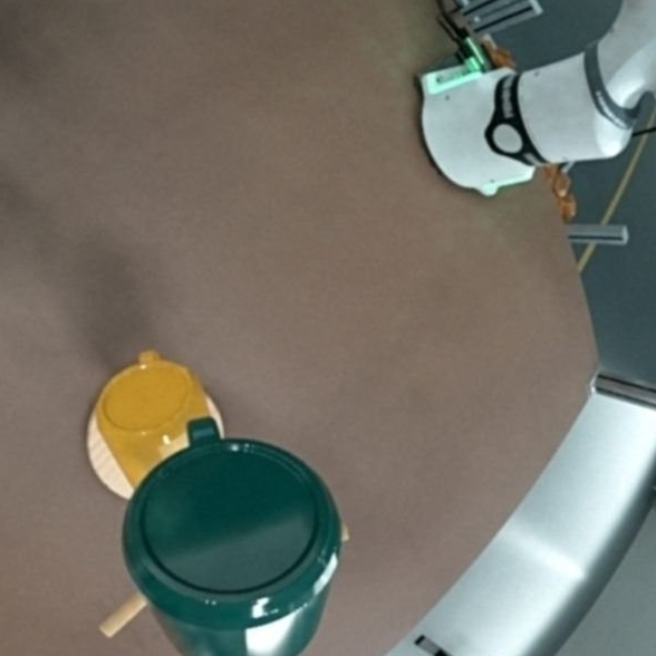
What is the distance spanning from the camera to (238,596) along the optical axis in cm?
9.3

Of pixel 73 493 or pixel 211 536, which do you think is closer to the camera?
pixel 211 536

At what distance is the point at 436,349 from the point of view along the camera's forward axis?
56.6 centimetres

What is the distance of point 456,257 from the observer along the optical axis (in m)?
0.567

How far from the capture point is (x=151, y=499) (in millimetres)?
116

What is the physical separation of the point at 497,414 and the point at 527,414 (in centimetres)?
10.0

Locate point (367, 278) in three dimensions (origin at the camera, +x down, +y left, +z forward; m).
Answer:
(-0.058, -0.046, 0.494)

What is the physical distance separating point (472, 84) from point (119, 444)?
508 millimetres

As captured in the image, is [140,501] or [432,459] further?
[432,459]

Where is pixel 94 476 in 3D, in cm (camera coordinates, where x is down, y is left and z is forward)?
(14.6, 22.9, 35.8)

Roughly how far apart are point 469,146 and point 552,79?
0.139m

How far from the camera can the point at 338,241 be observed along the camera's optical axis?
469 mm

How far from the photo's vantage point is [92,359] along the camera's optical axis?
0.350 meters

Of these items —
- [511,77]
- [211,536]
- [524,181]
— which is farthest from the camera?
[524,181]

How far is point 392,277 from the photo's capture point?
51.3 cm

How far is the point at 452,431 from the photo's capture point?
0.608 metres

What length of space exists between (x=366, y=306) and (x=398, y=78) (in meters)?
0.303
